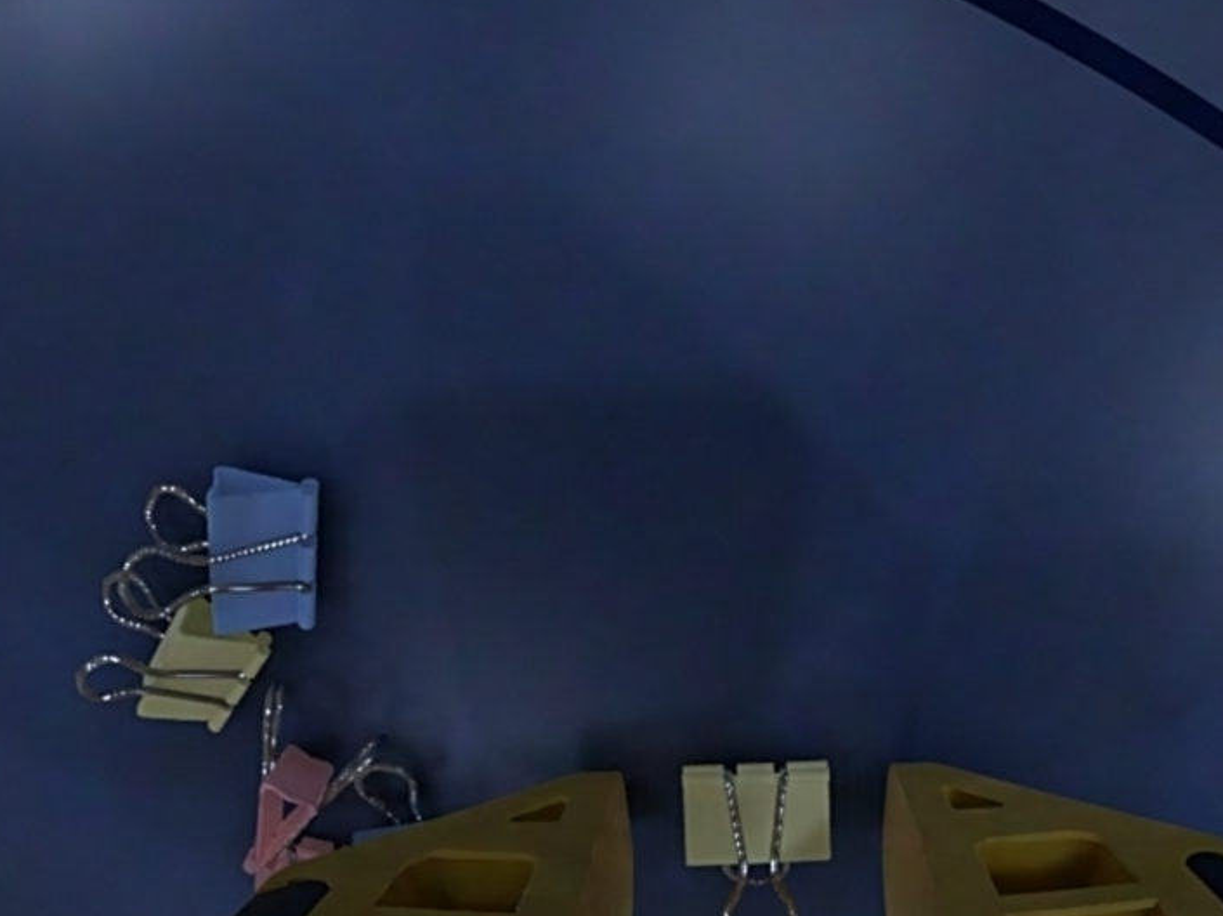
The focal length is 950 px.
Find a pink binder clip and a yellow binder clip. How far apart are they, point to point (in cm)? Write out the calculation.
Pink binder clip: at (302, 778), depth ≈ 8.9 cm
Yellow binder clip: at (715, 809), depth ≈ 9.2 cm
Offset in the image plane ≈ 4.2 cm
Depth offset = 9.2 − 8.9 = 0.3 cm
Straight-line distance = √(offset in the image plane² + depth offset²) = √(4.2² + 0.3²) = 4.2 cm
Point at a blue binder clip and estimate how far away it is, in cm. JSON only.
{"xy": [254, 580], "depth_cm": 7.8}
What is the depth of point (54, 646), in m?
0.090
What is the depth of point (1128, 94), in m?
0.062
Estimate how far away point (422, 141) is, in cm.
6.5
